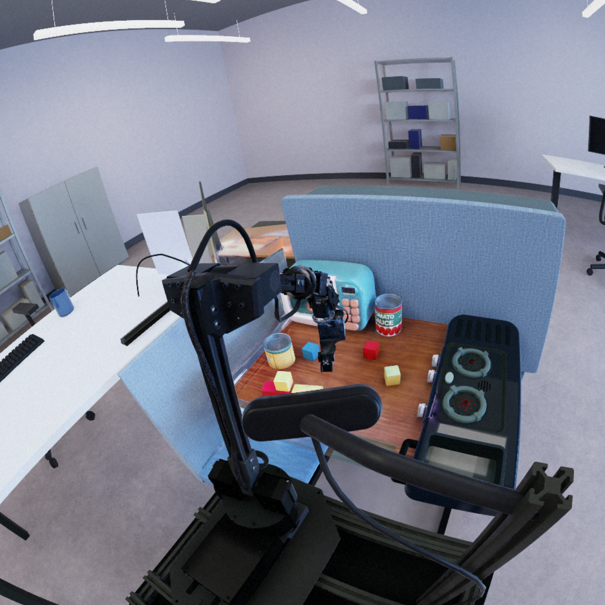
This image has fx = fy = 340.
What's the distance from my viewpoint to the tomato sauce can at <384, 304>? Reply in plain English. The camera sees the tomato sauce can at <384, 304> at a depth of 798 mm.
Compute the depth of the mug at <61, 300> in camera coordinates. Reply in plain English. The picture puts the mug at <61, 300> at a depth of 1113 mm.
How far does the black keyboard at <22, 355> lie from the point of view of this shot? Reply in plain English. In this image, the depth of the black keyboard at <22, 355> is roughly 928 mm.
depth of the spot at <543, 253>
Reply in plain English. The distance between the lens and the spot at <543, 253> is 592 mm.
